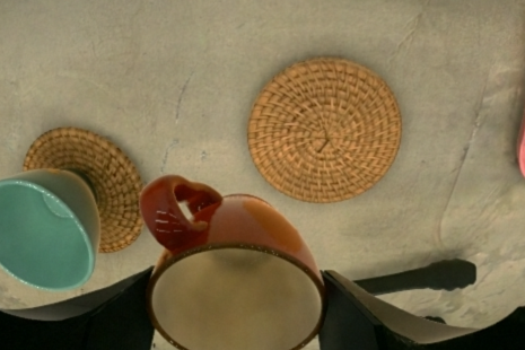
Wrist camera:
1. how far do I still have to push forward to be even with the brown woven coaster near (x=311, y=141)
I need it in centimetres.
10.2 cm
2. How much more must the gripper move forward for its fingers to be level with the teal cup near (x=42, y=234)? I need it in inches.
2.5 in
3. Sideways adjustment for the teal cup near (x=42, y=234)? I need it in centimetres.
left: 16.1 cm
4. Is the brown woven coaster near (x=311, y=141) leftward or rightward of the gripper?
right
